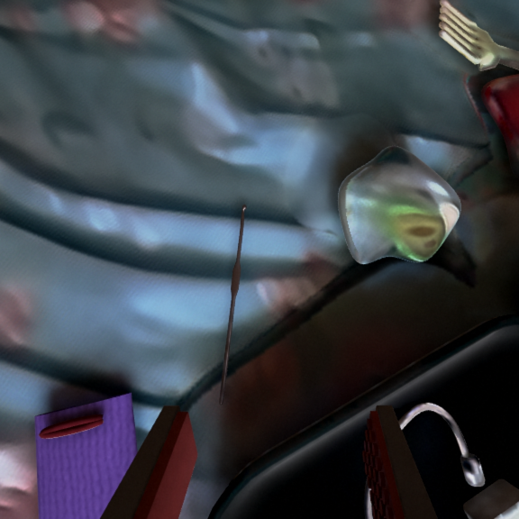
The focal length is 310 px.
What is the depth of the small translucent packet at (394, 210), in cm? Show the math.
True size ≈ 8.3 cm
Endpoints: (351, 254), (434, 171)
Apparent size = √((434 - 351)² + (254 - 171)²) = 117 px
Depth = focal length · true size / apparent size = 310 · 8.3 / 117 = 22.0 cm
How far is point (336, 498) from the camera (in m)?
0.185
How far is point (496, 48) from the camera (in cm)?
25.9
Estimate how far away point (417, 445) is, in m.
0.188
